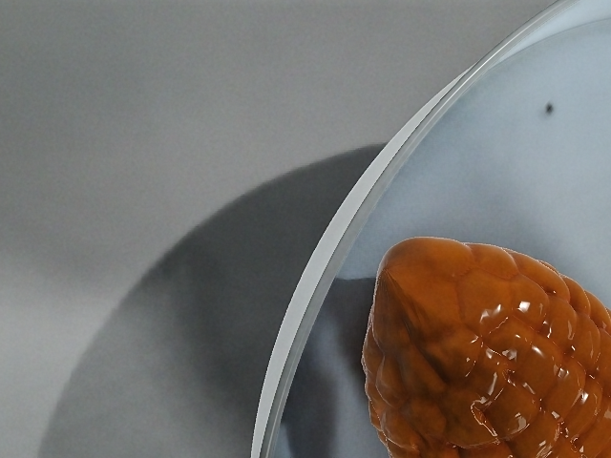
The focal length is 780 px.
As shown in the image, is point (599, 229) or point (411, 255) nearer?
point (411, 255)

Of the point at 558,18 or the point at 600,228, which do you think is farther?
the point at 600,228

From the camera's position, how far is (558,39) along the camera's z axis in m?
0.136

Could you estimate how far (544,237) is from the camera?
0.144 meters

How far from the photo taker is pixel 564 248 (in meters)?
0.147

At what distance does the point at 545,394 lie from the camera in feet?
0.331

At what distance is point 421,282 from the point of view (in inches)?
3.99

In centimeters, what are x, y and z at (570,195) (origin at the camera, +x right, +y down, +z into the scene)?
(4.9, -0.6, 14.5)

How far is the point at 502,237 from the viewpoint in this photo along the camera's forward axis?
13.9cm

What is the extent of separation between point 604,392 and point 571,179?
0.166 ft

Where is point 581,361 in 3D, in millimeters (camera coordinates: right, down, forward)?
(36, 17, 103)

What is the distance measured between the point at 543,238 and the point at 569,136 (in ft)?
0.062

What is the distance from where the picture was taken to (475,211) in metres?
0.135

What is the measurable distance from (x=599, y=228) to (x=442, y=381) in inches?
2.57

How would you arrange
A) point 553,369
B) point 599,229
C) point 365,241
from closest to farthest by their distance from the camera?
point 553,369, point 365,241, point 599,229

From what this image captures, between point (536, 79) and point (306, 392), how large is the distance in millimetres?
66

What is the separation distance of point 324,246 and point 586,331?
1.49 inches

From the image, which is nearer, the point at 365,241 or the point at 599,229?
the point at 365,241

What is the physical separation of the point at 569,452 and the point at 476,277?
1.02 inches

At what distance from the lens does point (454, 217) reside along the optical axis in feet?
0.437

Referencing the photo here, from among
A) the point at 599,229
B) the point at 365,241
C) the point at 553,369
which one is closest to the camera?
the point at 553,369

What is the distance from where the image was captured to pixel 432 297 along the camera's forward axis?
0.101 m

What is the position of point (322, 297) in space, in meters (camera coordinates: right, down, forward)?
(0.002, 0.009, 0.101)
